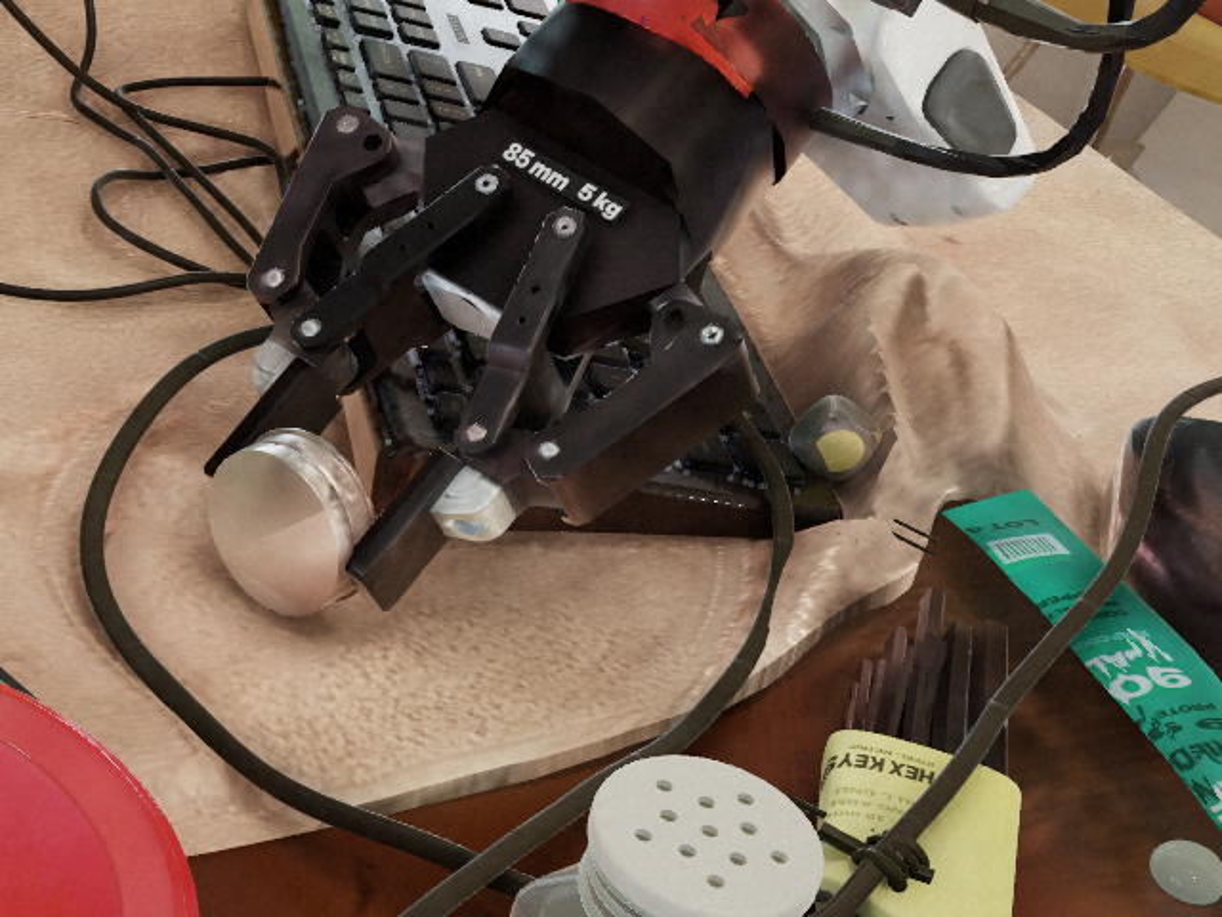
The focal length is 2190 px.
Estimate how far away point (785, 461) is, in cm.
63.4
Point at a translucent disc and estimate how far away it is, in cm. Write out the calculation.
Location: (1186, 870)
Edges: (1185, 840), (1185, 901)
Span in the image = 901 - 840 = 61 px
Actual span ~ 1.6 cm
Distance = focal length * actual span / span in the image = 2190 * 1.6 / 61 = 57.4 cm
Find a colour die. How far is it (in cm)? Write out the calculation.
Location: (827, 442)
Edges: (807, 410), (863, 466)
Span in the image = sqrt((863 - 807)**2 + (466 - 410)**2) = 79 px
Actual span ~ 2.4 cm
Distance = focal length * actual span / span in the image = 2190 * 2.4 / 79 = 66.5 cm
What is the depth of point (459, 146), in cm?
56.3
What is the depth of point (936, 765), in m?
0.518
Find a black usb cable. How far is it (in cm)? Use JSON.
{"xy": [125, 291], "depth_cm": 65.0}
